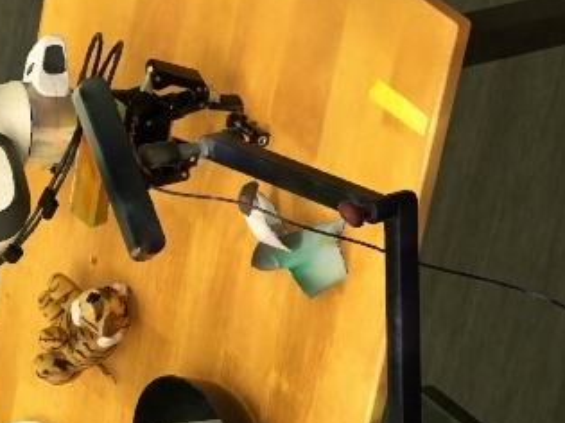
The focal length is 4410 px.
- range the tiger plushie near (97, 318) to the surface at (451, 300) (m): 0.89
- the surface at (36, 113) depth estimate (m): 4.32
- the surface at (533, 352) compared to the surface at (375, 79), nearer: surface at (375, 79)
